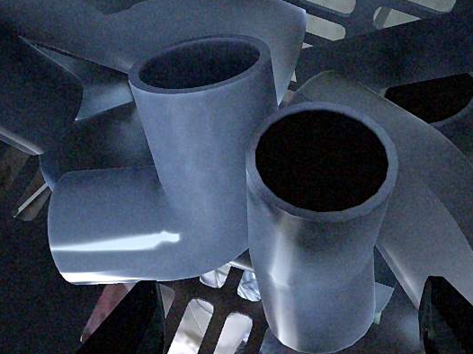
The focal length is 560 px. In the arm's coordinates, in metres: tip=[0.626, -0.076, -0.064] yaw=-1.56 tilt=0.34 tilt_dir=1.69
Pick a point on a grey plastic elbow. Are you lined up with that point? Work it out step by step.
Grey plastic elbow: at (200, 152)
Going straight down, the gripper lands at: (328, 226)
Offset right in the picture ≈ -0.047 m
Offset up in the picture ≈ 0.000 m
Picture right, in the arm's axes = (cos(yaw), sin(yaw)) = (cos(-1.56), sin(-1.56)) = (0.011, -1.000)
Picture up, in the arm's axes = (-sin(yaw), cos(yaw)) = (1.000, 0.011)
Move = offset right · picture right + offset up · picture up = -0.047 · (0.011, -1.000) + 0.000 · (1.000, 0.011) = (-0.001, 0.047) m
New position = tip + move = (0.626, -0.076) + (-0.001, 0.047) = (0.625, -0.029) m
Length of the move = √((-0.001)² + 0.047²) = 0.047 m
Lined up (within 0.02 m)? 0.047 ≥ 0.02, so no
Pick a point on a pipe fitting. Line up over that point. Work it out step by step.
Pipe fitting: at (314, 287)
Going straight down, the gripper lands at: (328, 226)
Offset right in the picture ≈ -0.004 m
Offset up in the picture ≈ -0.036 m
Picture right, in the arm's axes = (cos(yaw), sin(yaw)) = (cos(-1.56), sin(-1.56)) = (0.011, -1.000)
Picture up, in the arm's axes = (-sin(yaw), cos(yaw)) = (1.000, 0.011)
Move = offset right · picture right + offset up · picture up = -0.004 · (0.011, -1.000) + (-0.036) · (1.000, 0.011) = (-0.036, 0.004) m
New position = tip + move = (0.626, -0.076) + (-0.036, 0.004) = (0.590, -0.072) m
Length of the move = √((-0.036)² + 0.004²) = 0.036 m
Lined up before moving (within 0.02 m)? 0.036 ≥ 0.02, so no
